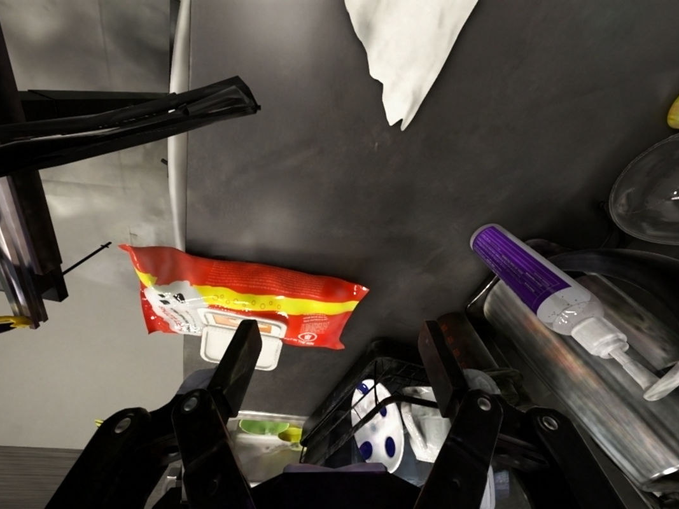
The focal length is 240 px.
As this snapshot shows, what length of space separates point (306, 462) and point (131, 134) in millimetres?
624

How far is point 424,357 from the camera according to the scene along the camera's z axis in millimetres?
120

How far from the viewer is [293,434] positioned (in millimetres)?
892

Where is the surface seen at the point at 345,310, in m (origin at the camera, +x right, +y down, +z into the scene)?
(0.011, 0.078, 0.330)

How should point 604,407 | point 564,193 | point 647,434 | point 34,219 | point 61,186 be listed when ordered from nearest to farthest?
1. point 647,434
2. point 604,407
3. point 564,193
4. point 34,219
5. point 61,186

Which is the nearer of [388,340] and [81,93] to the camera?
[388,340]

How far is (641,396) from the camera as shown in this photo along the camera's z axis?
0.666 feet

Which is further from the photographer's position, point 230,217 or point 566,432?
point 230,217

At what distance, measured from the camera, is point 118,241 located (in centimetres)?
126.6

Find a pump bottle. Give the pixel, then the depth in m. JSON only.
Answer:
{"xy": [580, 316], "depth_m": 0.196}

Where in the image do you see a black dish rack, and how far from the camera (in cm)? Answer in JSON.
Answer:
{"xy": [363, 421], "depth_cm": 35.6}

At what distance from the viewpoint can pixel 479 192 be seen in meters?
0.29

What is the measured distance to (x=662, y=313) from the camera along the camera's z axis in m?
0.30

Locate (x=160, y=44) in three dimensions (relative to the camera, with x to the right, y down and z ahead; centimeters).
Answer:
(-62.3, -73.3, 85.5)

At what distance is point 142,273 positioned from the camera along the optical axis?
0.902 ft

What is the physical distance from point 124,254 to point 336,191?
1.53 meters

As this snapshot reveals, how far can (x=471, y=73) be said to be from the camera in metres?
0.23

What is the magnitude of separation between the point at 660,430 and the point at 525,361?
12.3 centimetres

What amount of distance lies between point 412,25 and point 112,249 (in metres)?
1.67
